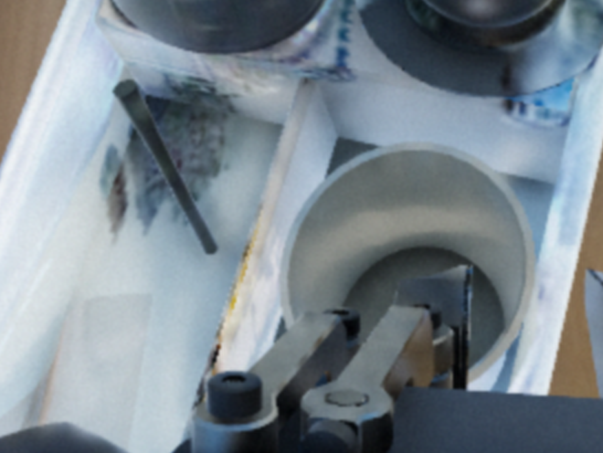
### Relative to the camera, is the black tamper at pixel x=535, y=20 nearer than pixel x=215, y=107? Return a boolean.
true

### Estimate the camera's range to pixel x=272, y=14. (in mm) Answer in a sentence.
The z-distance from the camera to pixel x=272, y=14 is 274mm.

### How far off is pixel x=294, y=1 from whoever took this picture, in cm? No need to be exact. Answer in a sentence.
Pixel x=294, y=1 sits 27cm from the camera.

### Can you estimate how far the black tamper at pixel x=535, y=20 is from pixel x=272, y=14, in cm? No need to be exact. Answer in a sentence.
Measured in 3D, the distance from pixel x=272, y=14 to the black tamper at pixel x=535, y=20 is 7cm.

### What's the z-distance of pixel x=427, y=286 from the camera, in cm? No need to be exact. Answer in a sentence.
The camera is separated from pixel x=427, y=286 by 20cm.

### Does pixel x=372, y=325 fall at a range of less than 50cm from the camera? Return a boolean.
true

